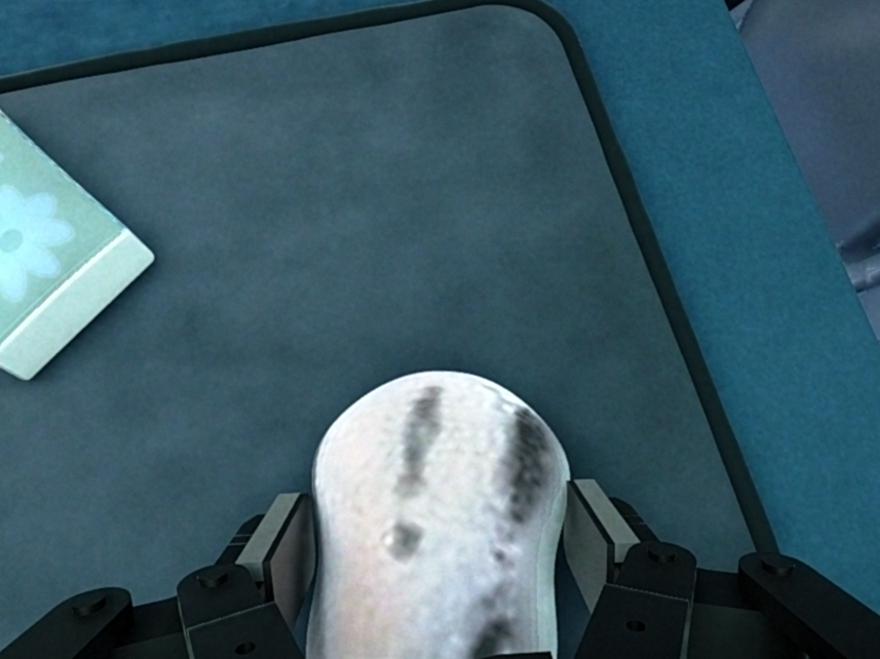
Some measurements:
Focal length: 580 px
Would you need to slide right to line up with the green tissue pack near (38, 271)? No
For this image, determine the depth of the green tissue pack. 16.5cm
in gripper frame, up/down to the green tissue pack? Up 6.3cm
